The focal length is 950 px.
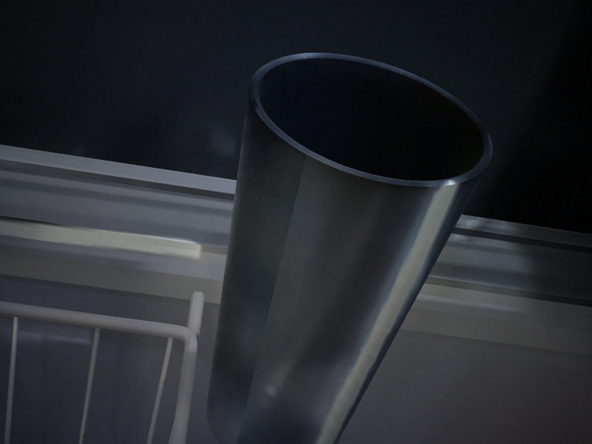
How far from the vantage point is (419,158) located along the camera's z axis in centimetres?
34.5

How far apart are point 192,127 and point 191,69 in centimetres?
3.4

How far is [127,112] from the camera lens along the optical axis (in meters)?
0.516

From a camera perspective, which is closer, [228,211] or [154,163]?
[228,211]

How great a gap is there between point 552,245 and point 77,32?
0.279m

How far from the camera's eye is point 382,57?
0.504 m

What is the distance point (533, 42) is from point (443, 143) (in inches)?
7.61

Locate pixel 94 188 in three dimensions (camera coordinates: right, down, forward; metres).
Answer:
(-0.103, -0.017, 0.487)

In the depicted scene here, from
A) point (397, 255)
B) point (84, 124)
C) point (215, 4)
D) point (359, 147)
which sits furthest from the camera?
point (84, 124)

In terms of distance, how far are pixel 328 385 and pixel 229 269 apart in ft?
0.176

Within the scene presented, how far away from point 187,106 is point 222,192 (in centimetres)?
5.2

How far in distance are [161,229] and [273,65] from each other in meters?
0.178

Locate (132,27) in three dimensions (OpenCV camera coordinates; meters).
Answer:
(-0.084, -0.101, 0.492)

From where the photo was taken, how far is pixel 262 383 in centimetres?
33.9

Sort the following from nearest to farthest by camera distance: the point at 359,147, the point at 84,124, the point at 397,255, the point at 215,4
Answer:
the point at 397,255 → the point at 359,147 → the point at 215,4 → the point at 84,124

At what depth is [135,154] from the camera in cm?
52.8

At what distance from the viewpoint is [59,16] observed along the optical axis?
0.488 meters

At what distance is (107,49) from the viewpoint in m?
0.498

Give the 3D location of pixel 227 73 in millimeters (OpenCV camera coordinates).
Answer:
(-36, -79, 506)

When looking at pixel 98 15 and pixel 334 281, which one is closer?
pixel 334 281

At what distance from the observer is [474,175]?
0.291 meters

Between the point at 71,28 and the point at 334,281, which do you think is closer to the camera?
the point at 334,281

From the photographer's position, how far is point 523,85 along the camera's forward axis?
514 mm
